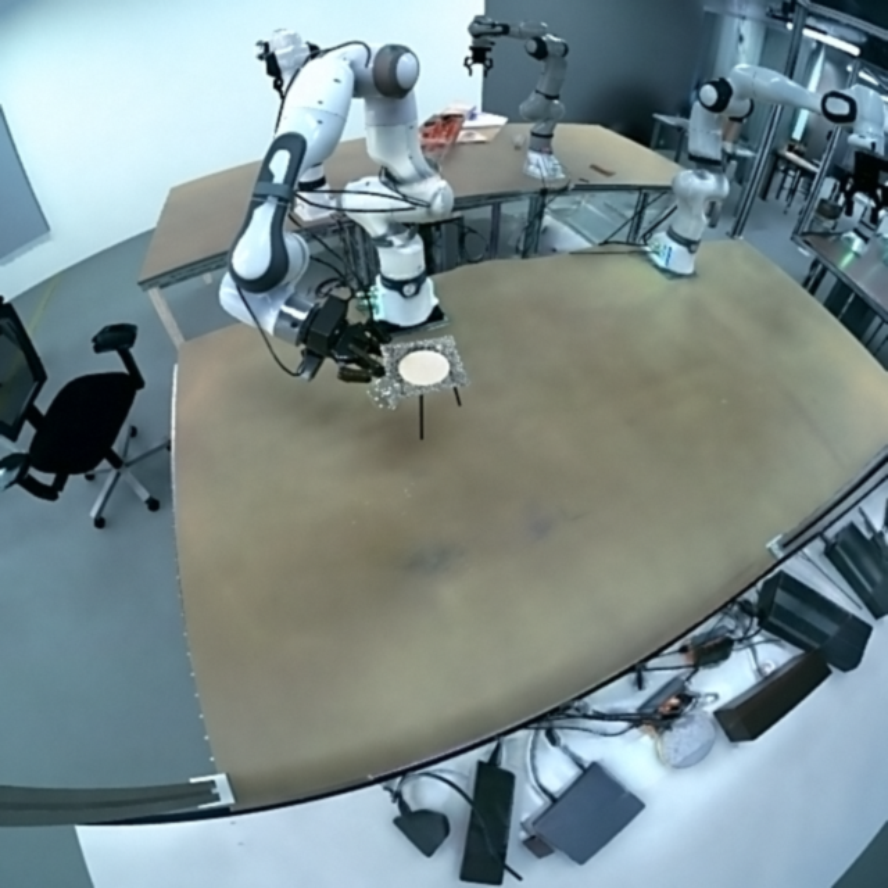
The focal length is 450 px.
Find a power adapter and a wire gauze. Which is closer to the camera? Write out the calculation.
Power adapter: at (490, 783), depth ≈ 53.1 cm
Wire gauze: at (419, 369), depth ≈ 70.5 cm
Comparison: 53.1 < 70.5
Closer: power adapter
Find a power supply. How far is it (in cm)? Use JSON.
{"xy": [833, 625], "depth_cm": 62.5}
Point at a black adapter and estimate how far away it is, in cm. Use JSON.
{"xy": [415, 826], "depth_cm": 50.0}
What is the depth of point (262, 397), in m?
1.022
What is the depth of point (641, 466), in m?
0.902
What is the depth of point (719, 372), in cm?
108.2
